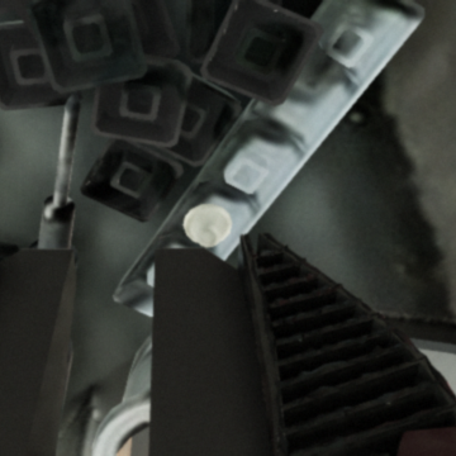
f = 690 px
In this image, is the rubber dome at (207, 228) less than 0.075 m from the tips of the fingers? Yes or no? yes
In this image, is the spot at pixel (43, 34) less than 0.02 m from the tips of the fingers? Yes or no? no
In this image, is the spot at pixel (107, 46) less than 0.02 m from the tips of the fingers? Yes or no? no
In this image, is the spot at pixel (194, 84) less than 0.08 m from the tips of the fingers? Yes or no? yes
